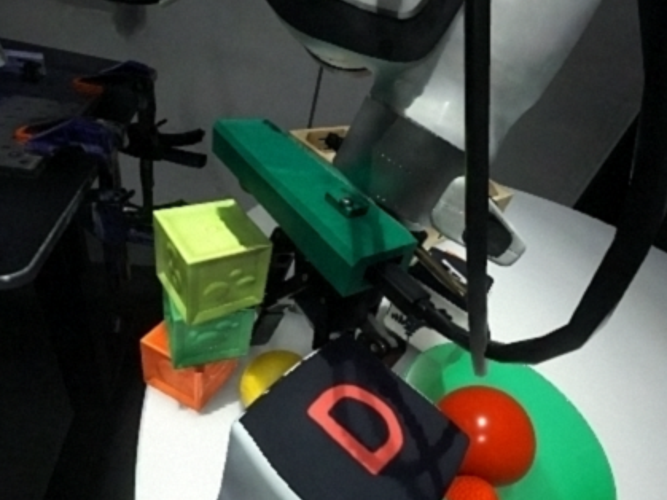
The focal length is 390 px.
### How far away from the viewer does the light green block seen at [207, 238] sit?
a: 34.0 cm
b: 49.0 cm
c: 23.6 cm
c

### How far off is the box seen at [308, 468] from the light green block seen at [207, 238]?
a: 7.7 cm
b: 4.1 cm
c: 2.2 cm
d: 14.3 cm
d

### Which is farther from the spot the photo was taken from, the orange block seen at [188, 392] or the box seen at [308, 468]?
a: the box
b: the orange block
b

### Does the dark green block seen at [209, 335] or point [198, 24] sit farther from the camera?
a: point [198, 24]
b: the dark green block seen at [209, 335]
a

